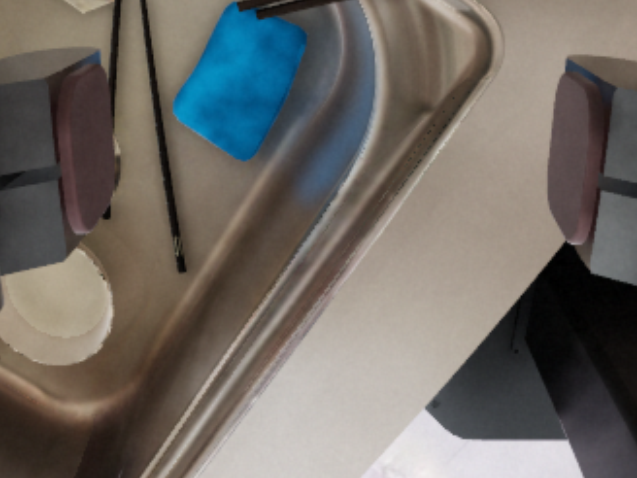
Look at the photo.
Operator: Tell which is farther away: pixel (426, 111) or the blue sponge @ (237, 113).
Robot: the blue sponge @ (237, 113)
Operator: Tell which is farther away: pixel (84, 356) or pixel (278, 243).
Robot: pixel (84, 356)
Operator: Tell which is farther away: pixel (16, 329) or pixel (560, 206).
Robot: pixel (16, 329)
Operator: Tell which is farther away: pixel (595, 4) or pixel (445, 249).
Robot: pixel (445, 249)
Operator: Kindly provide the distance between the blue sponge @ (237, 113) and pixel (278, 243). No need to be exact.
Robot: ~6 in
